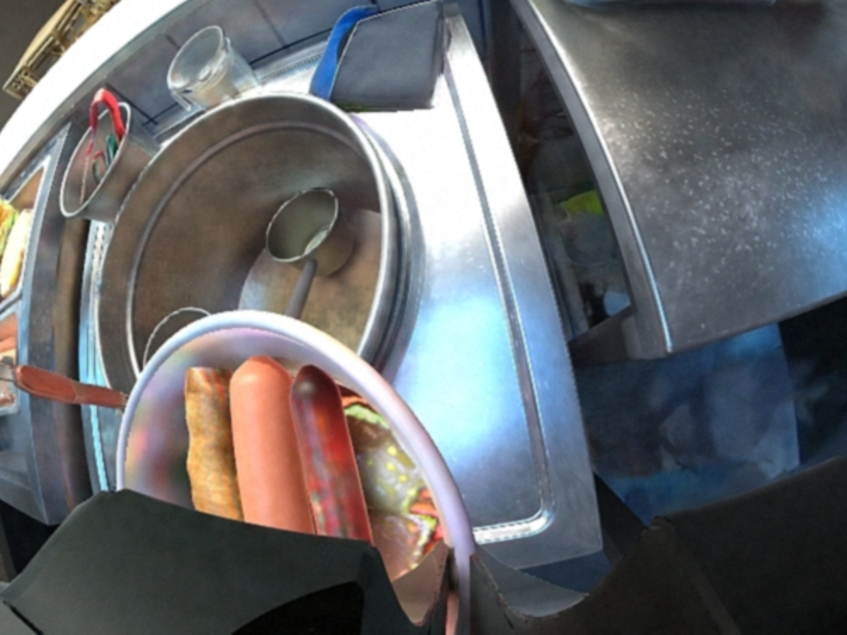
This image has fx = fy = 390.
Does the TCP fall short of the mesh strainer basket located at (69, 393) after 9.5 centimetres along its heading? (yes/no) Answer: Yes
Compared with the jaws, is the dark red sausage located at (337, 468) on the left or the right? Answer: left
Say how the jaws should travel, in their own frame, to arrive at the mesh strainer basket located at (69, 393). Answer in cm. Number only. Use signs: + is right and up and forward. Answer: -36.4, -5.2, 12.1
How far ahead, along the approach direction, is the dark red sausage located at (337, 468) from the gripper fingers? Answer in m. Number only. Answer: 0.012
